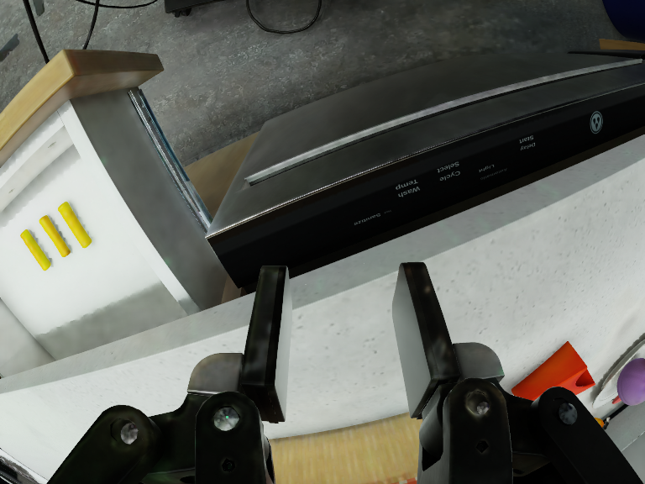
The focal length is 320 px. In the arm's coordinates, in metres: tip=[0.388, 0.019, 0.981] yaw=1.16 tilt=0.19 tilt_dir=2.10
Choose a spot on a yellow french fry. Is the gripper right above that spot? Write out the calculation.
Yellow french fry: pixel (33, 249)
Spot straight below the gripper: (289, 94)
Offset right in the picture: about -0.323 m
Offset up in the picture: about -0.085 m
Picture right, in the arm's axes = (cos(yaw), sin(yaw)) = (cos(1.16), sin(1.16)) = (0.399, 0.917)
Picture up, in the arm's axes = (-sin(yaw), cos(yaw)) = (-0.917, 0.399)
Move = offset right * picture right + offset up * picture up = -0.323 * (0.399, 0.917) + (-0.085) * (-0.917, 0.399) = (-0.051, -0.330) m
Goal = tip + move = (0.388, 0.019) + (-0.051, -0.330) = (0.337, -0.311) m
Length of the move = sqrt((-0.051)^2 + (-0.330)^2) = 0.334 m
Lined up (within 0.02 m)? 0.334 >= 0.02, so no
